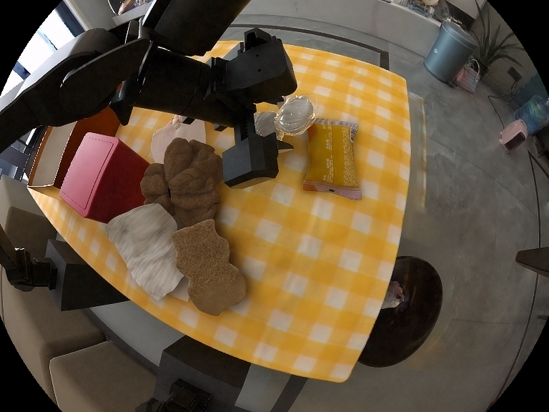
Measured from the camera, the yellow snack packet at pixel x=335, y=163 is 26.6 cm away.
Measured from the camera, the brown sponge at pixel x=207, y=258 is 23.3 cm away.
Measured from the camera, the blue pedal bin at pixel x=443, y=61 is 71.0 cm away.
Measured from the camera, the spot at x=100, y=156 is 20.0 cm away.
